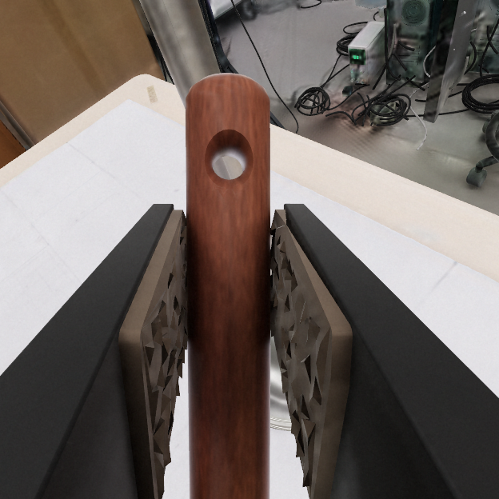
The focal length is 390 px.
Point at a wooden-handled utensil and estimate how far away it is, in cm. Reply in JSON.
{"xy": [218, 103], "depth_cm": 6.9}
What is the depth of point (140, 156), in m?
0.58
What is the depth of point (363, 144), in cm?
143.2
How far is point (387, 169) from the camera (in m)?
1.33
